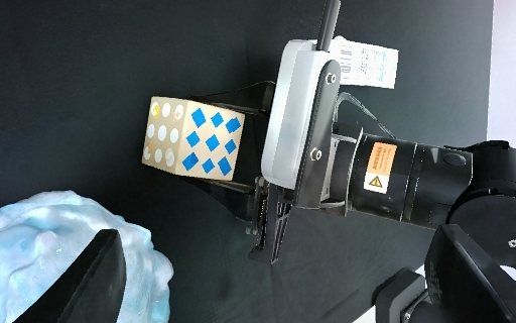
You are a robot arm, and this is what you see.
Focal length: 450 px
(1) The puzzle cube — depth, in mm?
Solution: Around 344 mm.
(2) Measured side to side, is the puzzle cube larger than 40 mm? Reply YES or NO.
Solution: YES.
